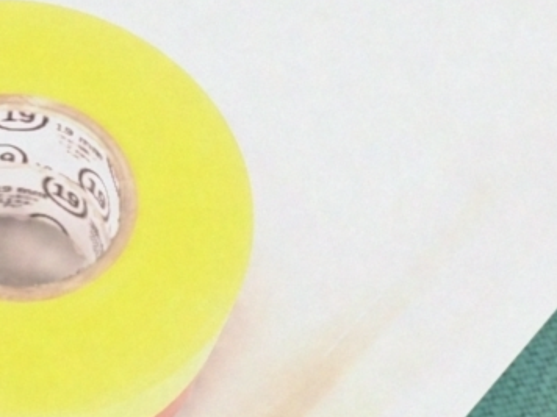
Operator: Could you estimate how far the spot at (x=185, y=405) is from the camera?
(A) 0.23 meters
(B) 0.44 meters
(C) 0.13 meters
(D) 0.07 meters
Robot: A
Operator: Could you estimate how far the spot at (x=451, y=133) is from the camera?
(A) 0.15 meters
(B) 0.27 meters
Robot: B
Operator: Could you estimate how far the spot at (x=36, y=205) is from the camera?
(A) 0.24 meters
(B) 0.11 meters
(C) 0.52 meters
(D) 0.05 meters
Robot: A
